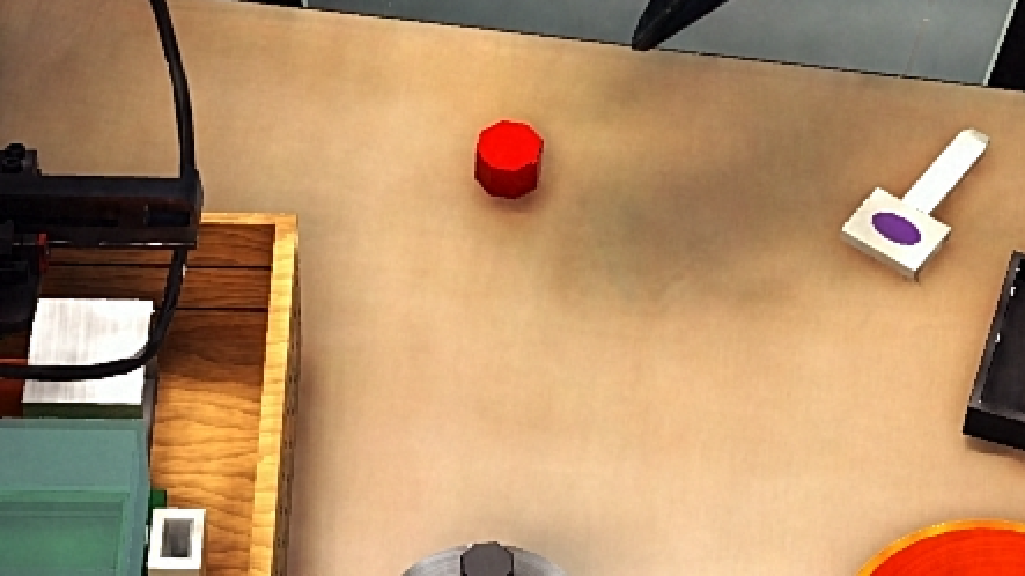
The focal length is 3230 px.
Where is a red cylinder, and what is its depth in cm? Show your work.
Pixel: (517, 176)
Edges: (504, 196), (513, 123)
Apparent span = √((513 - 504)² + (196 - 123)²) = 74 px
Actual span ≈ 2.4 cm
Depth = focal length · actual span / apparent span = 3230 · 2.4 / 74 = 104.8 cm
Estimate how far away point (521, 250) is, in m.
1.014
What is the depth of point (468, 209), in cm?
102.4
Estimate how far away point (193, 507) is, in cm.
92.9
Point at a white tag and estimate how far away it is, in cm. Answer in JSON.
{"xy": [898, 223], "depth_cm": 102.6}
